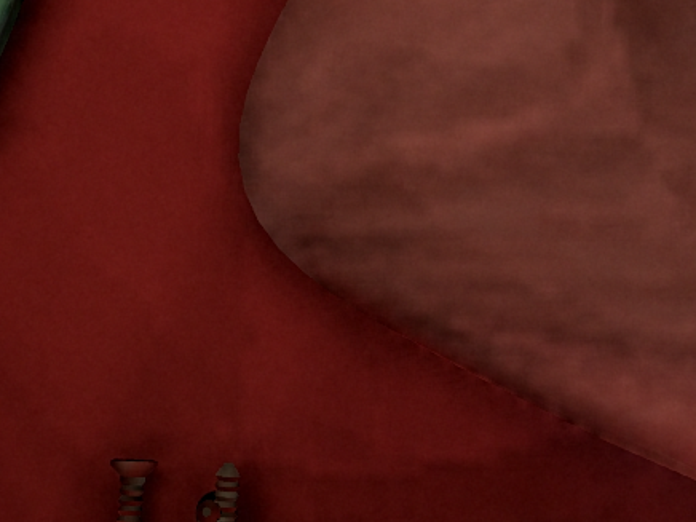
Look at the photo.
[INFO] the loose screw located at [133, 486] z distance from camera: 14.1 cm.
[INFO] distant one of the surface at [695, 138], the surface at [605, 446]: The surface at [605, 446].
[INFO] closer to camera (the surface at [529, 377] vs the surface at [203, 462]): The surface at [529, 377].
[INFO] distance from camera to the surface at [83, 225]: 15.3 cm.
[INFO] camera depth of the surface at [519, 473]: 15.1 cm.
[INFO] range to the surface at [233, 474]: 14.0 cm.
